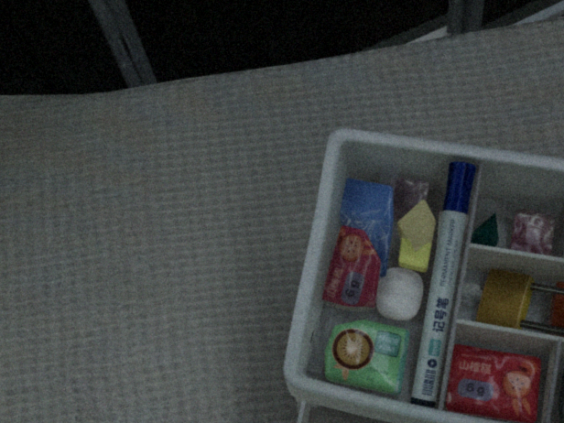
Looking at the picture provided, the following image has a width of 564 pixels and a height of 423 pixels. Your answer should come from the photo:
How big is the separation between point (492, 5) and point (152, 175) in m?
0.922

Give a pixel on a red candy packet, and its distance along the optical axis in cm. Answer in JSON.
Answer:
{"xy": [493, 381], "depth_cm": 55.7}

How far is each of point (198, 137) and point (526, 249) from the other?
0.373 meters

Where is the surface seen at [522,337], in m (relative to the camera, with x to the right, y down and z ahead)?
(0.135, 0.071, 0.549)

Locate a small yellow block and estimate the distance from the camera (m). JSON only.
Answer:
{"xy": [416, 235], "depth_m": 0.582}

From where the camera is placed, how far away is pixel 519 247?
58.7cm

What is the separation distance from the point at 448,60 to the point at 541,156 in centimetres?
32.9

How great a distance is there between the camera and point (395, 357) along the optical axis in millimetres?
567

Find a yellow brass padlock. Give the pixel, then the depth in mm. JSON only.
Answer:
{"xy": [509, 306], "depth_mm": 567}

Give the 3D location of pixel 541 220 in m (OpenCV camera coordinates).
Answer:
(0.157, 0.005, 0.592)

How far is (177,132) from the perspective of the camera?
87.9cm

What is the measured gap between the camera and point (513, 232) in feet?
1.941

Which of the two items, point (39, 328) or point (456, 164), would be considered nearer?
point (456, 164)

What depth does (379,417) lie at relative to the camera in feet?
1.858

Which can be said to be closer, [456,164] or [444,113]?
[456,164]

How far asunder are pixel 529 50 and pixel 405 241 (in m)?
0.361

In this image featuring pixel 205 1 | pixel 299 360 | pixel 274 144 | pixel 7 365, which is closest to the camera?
pixel 299 360

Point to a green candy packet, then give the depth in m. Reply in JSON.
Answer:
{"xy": [372, 363], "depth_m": 0.564}

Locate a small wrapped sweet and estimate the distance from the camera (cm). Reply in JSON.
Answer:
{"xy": [539, 228], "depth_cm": 59.1}

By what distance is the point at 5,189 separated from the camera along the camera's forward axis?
0.876 meters

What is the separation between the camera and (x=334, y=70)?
34.89 inches

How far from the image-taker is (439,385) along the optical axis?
572 mm
